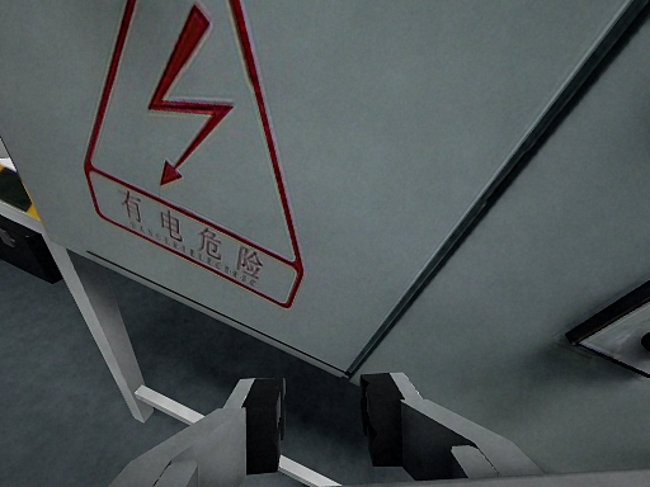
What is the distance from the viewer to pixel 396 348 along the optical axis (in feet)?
0.56

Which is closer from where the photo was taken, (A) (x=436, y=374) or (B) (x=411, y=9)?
(B) (x=411, y=9)

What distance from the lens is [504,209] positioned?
0.10 metres

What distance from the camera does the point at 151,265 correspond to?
8.06 inches

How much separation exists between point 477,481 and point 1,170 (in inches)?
20.15

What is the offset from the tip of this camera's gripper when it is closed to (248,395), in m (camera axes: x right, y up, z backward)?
(-0.022, 0.009, 0.014)

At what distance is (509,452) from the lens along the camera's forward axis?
0.149 feet

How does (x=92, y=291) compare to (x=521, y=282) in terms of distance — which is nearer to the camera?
(x=521, y=282)

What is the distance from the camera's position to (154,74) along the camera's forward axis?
11.8 cm

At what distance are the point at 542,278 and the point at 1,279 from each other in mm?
1769

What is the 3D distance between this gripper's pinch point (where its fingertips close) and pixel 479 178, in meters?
0.11

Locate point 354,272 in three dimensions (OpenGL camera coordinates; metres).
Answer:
(0.019, -0.018, -0.146)

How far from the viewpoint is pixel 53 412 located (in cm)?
75.8

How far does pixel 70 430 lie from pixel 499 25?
1277 mm

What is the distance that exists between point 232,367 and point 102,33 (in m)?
1.15

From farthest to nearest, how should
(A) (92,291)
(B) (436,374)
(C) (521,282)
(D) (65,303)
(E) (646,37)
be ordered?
(D) (65,303), (A) (92,291), (B) (436,374), (C) (521,282), (E) (646,37)

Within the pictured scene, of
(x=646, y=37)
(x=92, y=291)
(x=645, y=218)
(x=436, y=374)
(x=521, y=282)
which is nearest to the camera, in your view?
(x=646, y=37)

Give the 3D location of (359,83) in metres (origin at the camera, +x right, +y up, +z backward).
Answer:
(0.014, 0.066, -0.096)

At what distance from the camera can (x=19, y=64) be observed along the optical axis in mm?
137

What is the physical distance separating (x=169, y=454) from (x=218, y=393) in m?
1.11

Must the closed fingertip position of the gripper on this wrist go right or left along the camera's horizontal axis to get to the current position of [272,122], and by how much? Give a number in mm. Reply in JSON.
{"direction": "left", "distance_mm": 25}

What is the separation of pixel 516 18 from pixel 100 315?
66.2 cm

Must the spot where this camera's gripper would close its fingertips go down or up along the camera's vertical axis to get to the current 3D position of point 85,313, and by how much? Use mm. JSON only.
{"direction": "down", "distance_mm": 84}

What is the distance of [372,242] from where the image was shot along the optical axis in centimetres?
13.2

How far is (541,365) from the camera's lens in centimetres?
14.3

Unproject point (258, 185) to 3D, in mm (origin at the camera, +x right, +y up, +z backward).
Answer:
(-38, 33, -134)
